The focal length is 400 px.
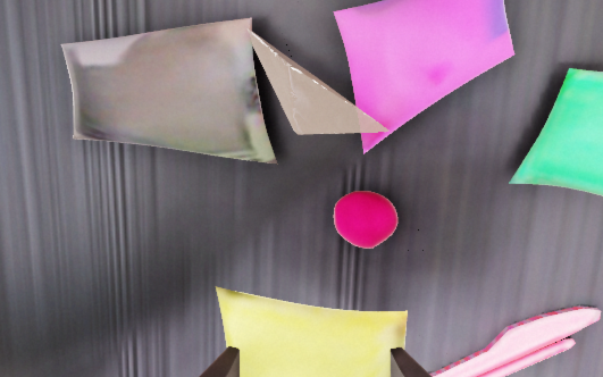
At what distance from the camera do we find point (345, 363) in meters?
0.099

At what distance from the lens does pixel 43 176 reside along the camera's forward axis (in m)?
0.181

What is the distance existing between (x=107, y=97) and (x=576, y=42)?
7.51 inches

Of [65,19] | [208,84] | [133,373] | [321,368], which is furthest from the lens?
[133,373]

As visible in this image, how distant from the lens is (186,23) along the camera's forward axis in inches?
6.70

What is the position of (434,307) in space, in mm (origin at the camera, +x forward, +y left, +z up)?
(187, -63, -56)

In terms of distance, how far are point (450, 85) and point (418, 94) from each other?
0.50 inches

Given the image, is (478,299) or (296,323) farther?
(478,299)

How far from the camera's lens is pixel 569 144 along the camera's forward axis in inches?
5.73

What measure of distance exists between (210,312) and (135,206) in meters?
0.060

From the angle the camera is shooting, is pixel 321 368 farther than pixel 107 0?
No

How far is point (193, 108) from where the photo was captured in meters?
0.153

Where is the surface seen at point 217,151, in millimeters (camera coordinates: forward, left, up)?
(161, 33, 14)

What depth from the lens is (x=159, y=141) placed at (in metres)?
0.161

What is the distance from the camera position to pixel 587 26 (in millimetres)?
167

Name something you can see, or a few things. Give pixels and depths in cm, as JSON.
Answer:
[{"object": "pink knife", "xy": [493, 357], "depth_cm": 18.7}, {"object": "grey-brown packet", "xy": [135, 78], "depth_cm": 15.2}, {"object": "magenta packet", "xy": [403, 55], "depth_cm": 14.9}]

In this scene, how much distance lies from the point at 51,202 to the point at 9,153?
26 mm

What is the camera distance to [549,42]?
16.9 centimetres
